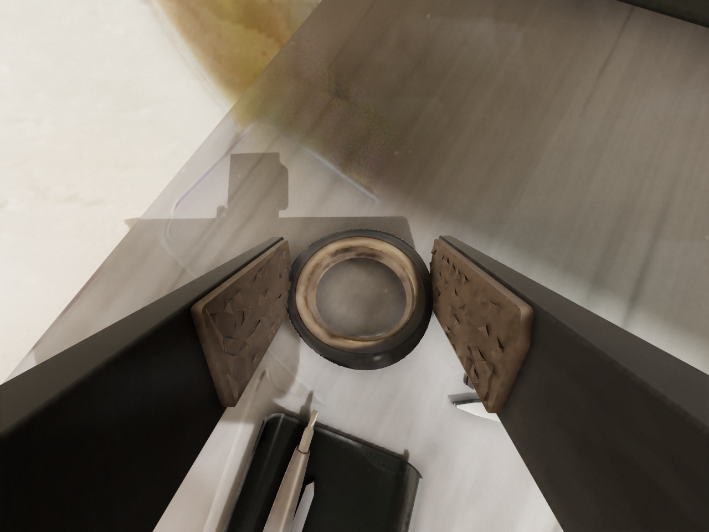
hey which is further back, the spot at pixel (100, 221) or the black tape roll seen at (306, 313)
Reply in plain English. I think the spot at pixel (100, 221).
Looking at this photo, what's the depth of the spot at pixel (138, 131)? Reply in plain English. I'd say 16.2 centimeters.
How far off is the spot at pixel (320, 396) from whoever took this picture? Reply in plain English. Around 9.9 centimeters.
Give me the direct distance from the black tape roll seen at (306, 313) to the spot at pixel (321, 178). Reply in plain English. Approximately 8.3 centimeters.
Please tell me the depth of the spot at pixel (94, 332) as seen from the camera. Reply in plain English. About 11.0 centimeters.
So how far away from us is the spot at pixel (450, 300) in this picture? Reply in plain English. Roughly 6.1 centimeters from the viewpoint.
What's the z-distance of the spot at pixel (274, 259) from the camera? Reply in plain English. 6.4 centimeters from the camera.
Is the camera more than 30 centimeters away from the spot at pixel (321, 178)? Return a boolean. false
